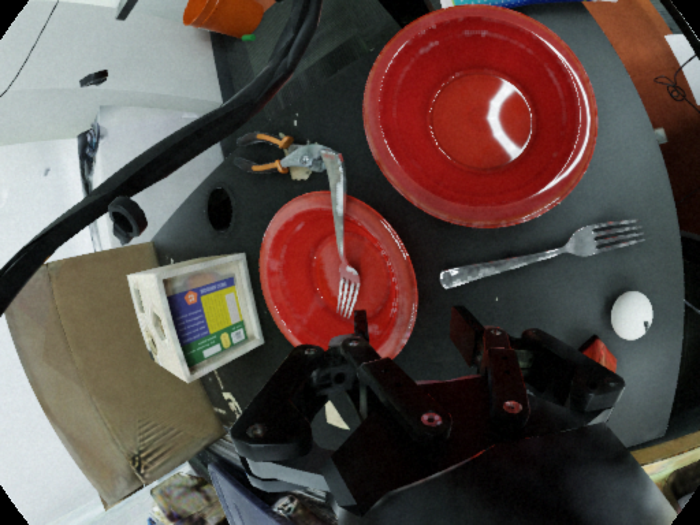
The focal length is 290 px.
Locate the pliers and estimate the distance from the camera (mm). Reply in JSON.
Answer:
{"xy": [308, 152], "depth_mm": 286}

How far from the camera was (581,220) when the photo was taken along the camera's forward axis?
0.178 meters

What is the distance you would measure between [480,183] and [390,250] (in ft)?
0.292

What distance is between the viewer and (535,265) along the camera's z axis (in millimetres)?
207

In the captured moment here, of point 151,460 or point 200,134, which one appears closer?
point 200,134

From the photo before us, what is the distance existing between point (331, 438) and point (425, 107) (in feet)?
1.475

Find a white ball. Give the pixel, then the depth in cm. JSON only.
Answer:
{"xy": [635, 305], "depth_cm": 13.8}

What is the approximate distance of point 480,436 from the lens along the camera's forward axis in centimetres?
6.4

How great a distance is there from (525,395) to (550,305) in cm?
18.1

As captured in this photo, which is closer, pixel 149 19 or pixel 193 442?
pixel 193 442

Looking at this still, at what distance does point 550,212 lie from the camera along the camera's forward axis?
19.2 centimetres

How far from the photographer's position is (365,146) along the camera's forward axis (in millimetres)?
263

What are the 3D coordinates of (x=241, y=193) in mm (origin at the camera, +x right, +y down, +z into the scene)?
(-150, -95, 366)

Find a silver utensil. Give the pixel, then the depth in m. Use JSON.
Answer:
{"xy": [585, 235], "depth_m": 0.177}

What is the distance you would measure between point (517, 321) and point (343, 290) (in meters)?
0.181

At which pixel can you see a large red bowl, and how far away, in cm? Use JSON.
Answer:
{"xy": [524, 105], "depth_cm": 18.1}

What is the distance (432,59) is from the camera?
187 millimetres

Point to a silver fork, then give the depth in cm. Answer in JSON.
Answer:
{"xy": [337, 167], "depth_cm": 20.0}

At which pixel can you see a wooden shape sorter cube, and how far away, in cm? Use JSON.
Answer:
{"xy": [196, 297], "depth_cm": 32.2}

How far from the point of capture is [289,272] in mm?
310

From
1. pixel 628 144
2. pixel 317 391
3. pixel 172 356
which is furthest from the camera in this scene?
pixel 172 356

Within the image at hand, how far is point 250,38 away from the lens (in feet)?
3.885

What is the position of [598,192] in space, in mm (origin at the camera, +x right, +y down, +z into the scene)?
(202, -57, 165)
